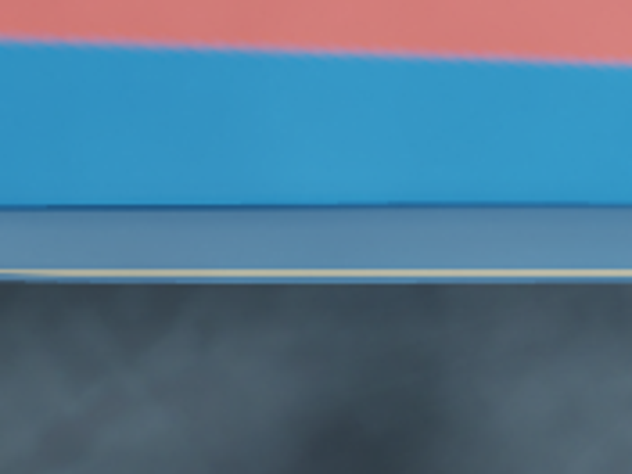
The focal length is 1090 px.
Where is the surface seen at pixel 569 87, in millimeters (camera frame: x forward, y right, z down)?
(59, 13, -8)

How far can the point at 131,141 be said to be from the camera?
0.052 metres

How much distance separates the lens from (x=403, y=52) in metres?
0.056

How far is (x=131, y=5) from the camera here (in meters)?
0.052

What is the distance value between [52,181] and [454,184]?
20 mm

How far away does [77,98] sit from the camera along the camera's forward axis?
0.168ft

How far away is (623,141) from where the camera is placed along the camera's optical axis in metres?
0.059

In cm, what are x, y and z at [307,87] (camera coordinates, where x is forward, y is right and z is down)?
(5.4, -0.1, -0.7)

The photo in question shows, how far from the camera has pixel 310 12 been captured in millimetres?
55

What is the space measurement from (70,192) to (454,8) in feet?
0.071

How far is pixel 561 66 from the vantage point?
0.059 metres

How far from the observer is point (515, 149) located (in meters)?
0.057

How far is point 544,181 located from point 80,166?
0.024 meters

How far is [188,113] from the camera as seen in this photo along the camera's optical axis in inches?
2.07

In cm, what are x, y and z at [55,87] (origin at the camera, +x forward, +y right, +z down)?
(5.1, -1.2, -0.7)
